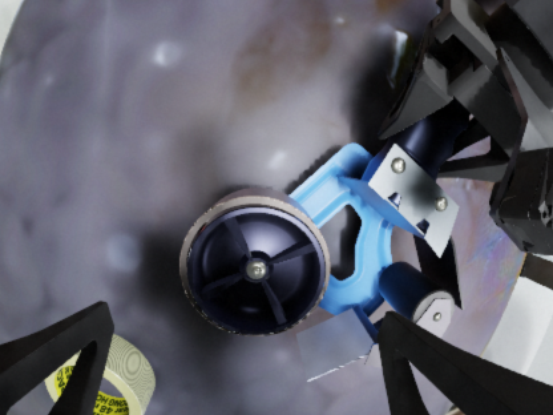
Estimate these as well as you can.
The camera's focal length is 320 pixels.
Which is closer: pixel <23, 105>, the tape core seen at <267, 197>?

tape core seen at <267, 197>

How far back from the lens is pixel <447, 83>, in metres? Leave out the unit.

0.128

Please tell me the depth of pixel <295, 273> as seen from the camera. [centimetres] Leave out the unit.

18.6

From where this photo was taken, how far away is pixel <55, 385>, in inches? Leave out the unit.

8.4

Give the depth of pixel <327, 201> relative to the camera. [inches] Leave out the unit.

8.7

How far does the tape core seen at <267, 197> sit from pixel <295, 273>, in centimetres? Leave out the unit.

5.0

